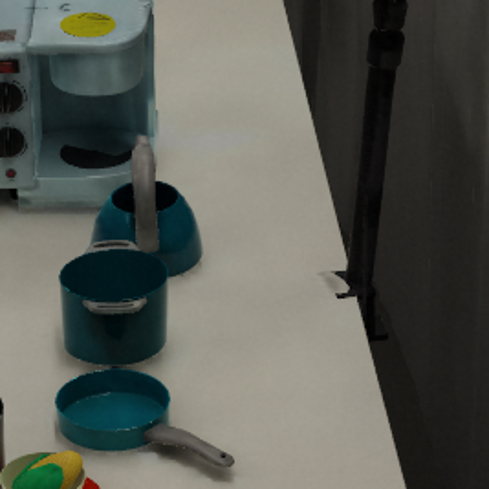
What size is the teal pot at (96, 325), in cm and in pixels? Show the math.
True size ≈ 11.1 cm
Opposite edges: (60, 303), (168, 303)
Apparent size = 168 − 60 = 108 px
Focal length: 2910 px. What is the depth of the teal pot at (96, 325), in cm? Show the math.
Distance from the camera = focal length × true size / apparent size = 2910 × 11.1 / 108 = 299.1 cm
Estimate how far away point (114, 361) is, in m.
2.985
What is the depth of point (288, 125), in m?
3.452
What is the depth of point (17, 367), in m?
3.004
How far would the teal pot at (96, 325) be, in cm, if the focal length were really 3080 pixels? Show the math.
Distance from the camera = focal length × true size / apparent size = 3080 × 11.1 / 108 = 316.6 cm
